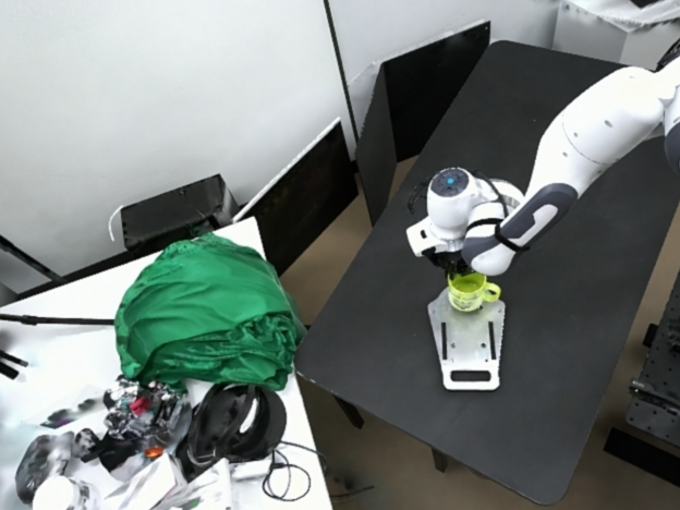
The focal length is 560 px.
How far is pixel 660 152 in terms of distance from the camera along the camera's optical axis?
1553 millimetres

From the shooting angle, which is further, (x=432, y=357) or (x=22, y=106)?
(x=22, y=106)

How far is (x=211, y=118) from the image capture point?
2.132 meters

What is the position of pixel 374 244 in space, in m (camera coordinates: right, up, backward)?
(0.095, 0.028, -1.566)

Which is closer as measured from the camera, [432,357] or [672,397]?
[672,397]

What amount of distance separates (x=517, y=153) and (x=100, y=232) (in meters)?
1.728

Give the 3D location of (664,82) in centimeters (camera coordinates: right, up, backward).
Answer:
(43.2, 23.0, -76.0)

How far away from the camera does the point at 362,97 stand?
7.542 feet

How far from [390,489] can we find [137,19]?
5.645 ft

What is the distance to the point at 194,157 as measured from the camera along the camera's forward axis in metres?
2.252

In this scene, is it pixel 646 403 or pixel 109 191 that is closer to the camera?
pixel 646 403

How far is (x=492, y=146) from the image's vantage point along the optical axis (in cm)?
167.0

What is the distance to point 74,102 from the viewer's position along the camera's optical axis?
1896 millimetres

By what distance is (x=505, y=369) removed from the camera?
1319 millimetres

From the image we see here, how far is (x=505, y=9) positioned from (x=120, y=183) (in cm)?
164.6

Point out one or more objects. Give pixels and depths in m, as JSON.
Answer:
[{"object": "green cloth", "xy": [241, 328], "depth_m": 1.402}, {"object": "silver metal plate", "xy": [474, 355], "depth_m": 1.330}]

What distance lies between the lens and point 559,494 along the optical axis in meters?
1.164

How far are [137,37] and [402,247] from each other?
3.557 ft
